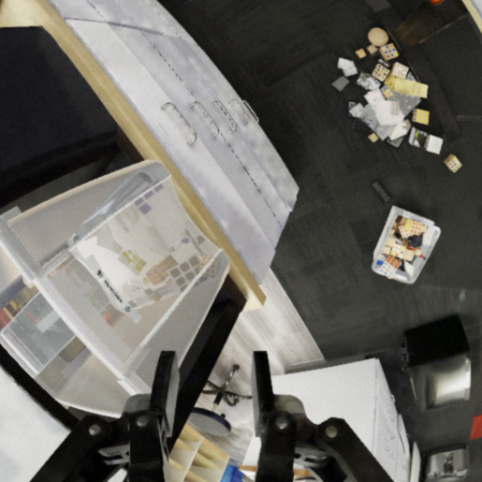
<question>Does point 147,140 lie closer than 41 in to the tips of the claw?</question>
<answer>Yes</answer>
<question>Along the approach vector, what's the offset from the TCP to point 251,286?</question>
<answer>Approx. 15.1 in</answer>
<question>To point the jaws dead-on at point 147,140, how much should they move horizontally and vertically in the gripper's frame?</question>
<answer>Left 5.1 in; up 4.4 in</answer>
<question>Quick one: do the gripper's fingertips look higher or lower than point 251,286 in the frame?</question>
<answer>Lower</answer>
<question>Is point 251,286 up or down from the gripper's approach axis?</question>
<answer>Down</answer>
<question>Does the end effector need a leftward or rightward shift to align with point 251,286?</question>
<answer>Right</answer>
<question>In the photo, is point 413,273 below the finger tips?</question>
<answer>No</answer>
